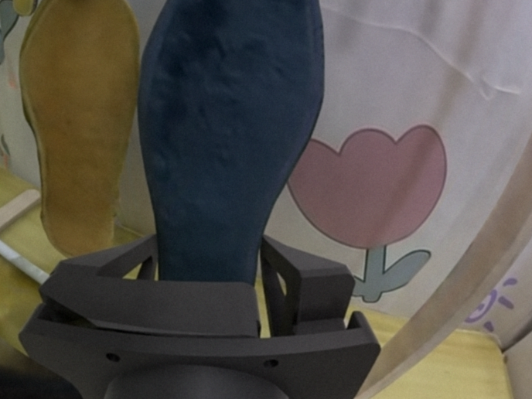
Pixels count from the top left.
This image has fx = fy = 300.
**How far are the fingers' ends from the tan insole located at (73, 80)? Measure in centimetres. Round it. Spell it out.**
Twelve centimetres.

